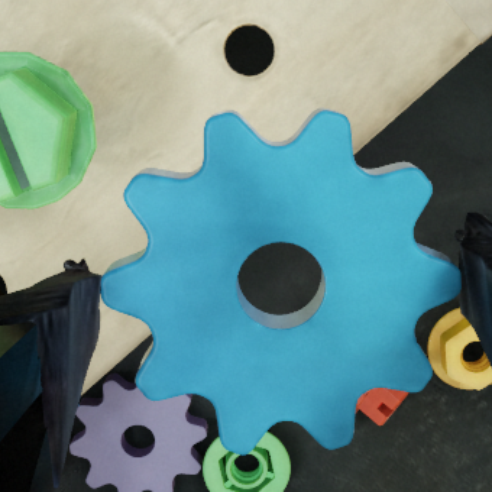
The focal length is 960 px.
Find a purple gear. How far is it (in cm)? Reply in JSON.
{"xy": [151, 463], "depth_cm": 37.7}
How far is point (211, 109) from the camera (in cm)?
23.9
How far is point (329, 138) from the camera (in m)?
0.140
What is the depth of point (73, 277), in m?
0.141
